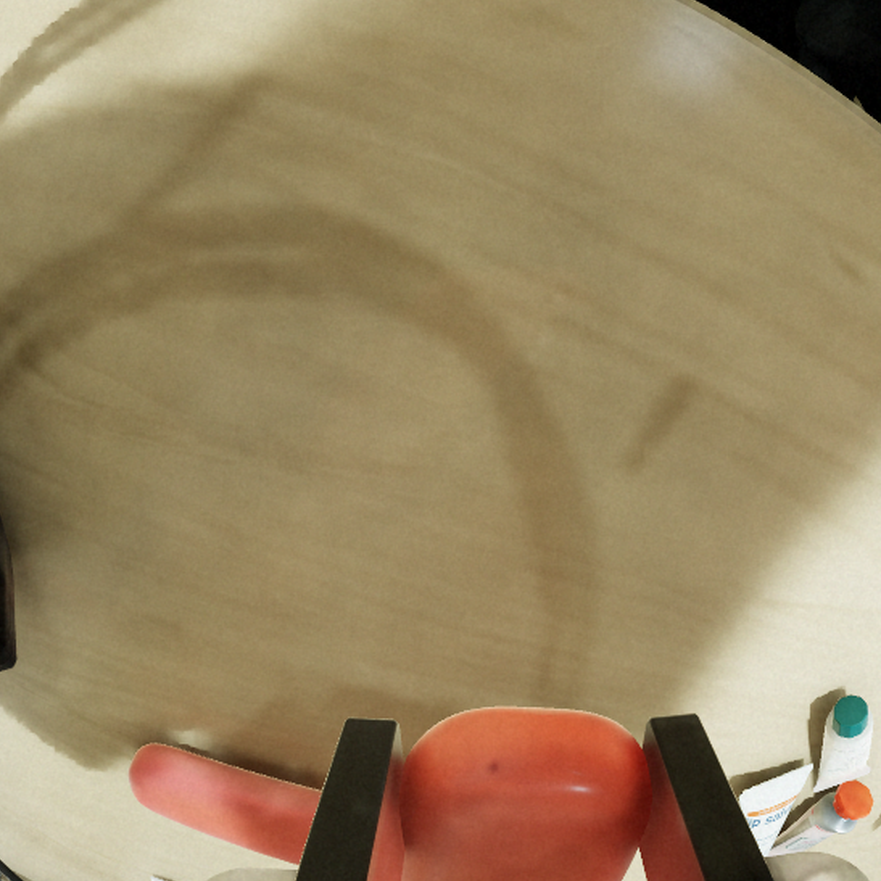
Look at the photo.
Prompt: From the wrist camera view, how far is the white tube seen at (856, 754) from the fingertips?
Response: Roughly 13.7cm.

